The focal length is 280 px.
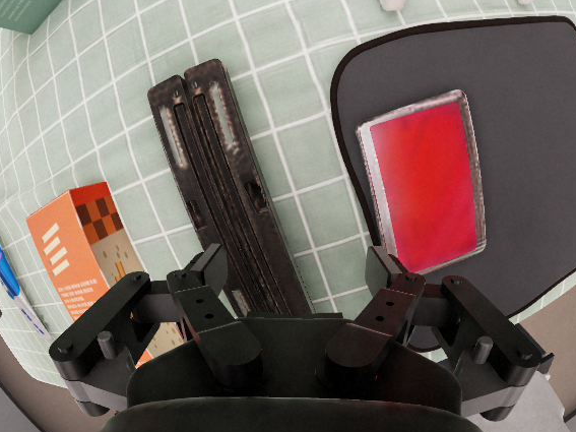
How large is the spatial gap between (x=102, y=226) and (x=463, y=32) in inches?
12.73

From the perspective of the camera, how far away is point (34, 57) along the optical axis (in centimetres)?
17.4

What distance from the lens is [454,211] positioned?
0.596 ft

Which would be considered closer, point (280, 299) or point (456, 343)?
point (456, 343)

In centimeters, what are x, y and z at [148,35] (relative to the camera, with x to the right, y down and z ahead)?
(-11.5, -14.0, 17.1)

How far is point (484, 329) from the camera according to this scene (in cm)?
6.6

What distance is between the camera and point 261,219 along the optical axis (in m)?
0.189

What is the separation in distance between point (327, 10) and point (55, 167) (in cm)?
28.5

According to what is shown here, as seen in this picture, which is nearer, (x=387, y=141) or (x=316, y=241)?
(x=387, y=141)

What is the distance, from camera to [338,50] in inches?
6.59

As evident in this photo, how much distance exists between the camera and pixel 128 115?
0.628 feet

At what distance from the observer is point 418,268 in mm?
197

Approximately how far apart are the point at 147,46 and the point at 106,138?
0.085 m

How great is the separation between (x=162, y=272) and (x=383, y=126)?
218mm

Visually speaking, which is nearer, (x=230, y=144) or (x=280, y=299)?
(x=230, y=144)

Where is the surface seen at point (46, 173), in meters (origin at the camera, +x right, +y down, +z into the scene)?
(-0.253, -0.035, 0.213)

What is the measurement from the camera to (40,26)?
16.6cm
